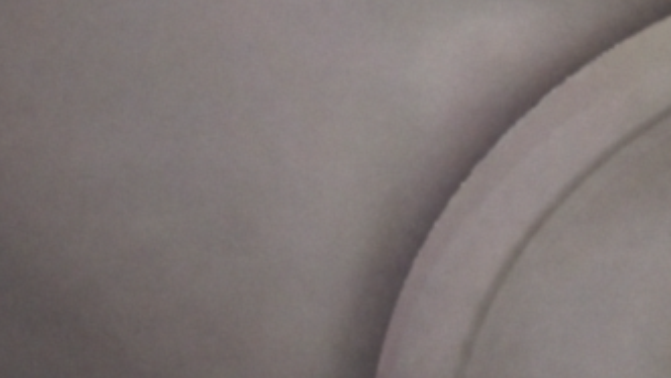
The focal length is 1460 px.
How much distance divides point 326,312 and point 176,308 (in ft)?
0.074

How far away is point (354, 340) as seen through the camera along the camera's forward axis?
0.214 metres

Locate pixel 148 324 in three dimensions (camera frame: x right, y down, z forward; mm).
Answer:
(-28, 20, 219)

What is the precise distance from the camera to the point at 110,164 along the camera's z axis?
0.692 feet

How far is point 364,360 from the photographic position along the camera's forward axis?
0.215 meters

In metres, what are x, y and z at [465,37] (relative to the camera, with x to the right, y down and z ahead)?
(0.017, -0.020, 0.194)

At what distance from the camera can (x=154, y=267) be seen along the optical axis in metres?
0.216

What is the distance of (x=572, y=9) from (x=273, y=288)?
0.060 metres

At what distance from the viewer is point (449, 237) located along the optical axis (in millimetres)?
191

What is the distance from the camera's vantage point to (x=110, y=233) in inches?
8.46

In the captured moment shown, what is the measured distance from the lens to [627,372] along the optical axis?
8.11 inches

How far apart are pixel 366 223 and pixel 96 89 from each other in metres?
0.043

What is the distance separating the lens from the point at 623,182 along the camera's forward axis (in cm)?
18.8

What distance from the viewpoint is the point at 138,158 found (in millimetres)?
210

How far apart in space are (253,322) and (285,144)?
0.029m

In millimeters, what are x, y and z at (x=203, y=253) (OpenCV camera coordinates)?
(-19, 9, 213)
